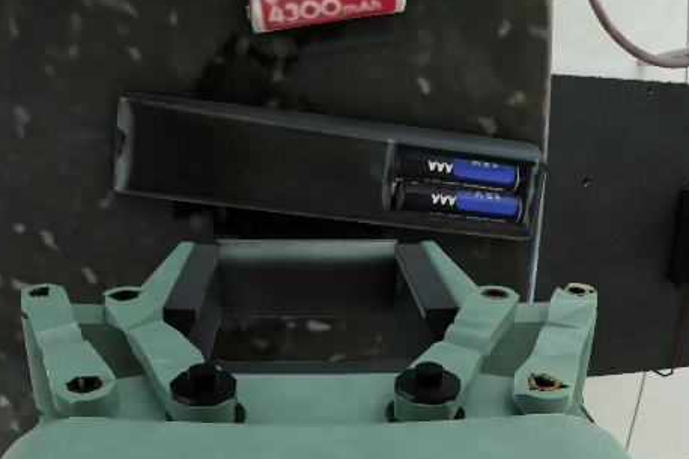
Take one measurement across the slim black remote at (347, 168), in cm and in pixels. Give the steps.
Actual span: about 14.9 cm
Opposite edges: (115, 141), (541, 191)
Span in the image = sqrt((541 - 115)^2 + (191 - 141)^2) = 429 px
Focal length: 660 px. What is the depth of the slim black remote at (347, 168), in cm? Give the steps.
Distance from the camera = focal length * actual span / span in the image = 660 * 14.9 / 429 = 22.9 cm
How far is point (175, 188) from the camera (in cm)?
22.2
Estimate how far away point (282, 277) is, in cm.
19.2
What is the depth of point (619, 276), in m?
1.035
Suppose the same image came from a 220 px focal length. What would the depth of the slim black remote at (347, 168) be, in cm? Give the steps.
Distance from the camera = focal length * actual span / span in the image = 220 * 14.9 / 429 = 7.6 cm
